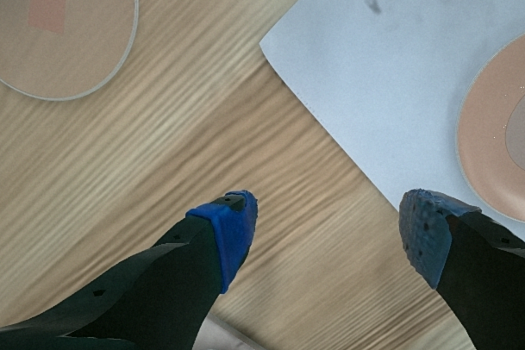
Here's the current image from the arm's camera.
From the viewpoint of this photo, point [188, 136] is 17 cm away.
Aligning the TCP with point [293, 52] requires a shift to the left.
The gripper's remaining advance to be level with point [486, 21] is 7 cm.
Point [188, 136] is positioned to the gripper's left.
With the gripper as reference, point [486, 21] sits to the right.
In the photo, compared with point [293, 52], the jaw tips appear lower.
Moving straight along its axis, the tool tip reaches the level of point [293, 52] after 6 cm.
